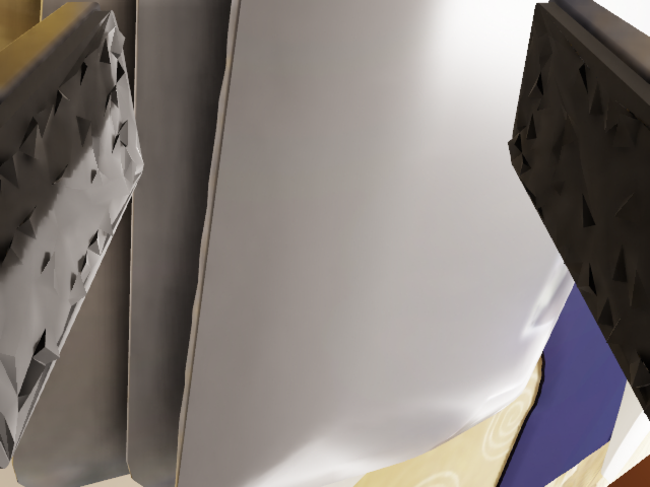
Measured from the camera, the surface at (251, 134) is 0.123 meters away.
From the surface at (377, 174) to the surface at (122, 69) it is 0.069 meters.
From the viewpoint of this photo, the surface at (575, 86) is 0.067 meters away.
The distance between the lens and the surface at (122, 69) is 0.082 meters.
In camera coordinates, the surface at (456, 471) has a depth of 0.444 meters.
